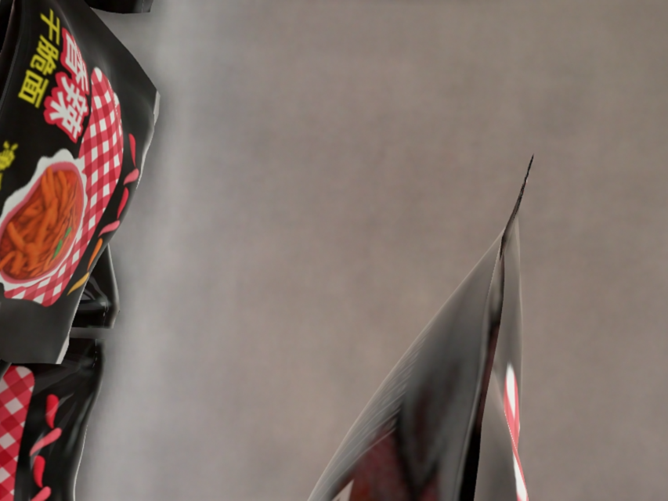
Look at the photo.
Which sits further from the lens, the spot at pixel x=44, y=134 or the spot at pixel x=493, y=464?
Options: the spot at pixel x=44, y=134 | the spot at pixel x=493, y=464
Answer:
the spot at pixel x=44, y=134
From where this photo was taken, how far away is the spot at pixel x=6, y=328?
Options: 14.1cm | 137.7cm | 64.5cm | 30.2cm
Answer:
30.2cm
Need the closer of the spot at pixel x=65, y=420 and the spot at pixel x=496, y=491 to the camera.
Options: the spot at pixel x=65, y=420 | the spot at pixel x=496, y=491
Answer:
the spot at pixel x=496, y=491
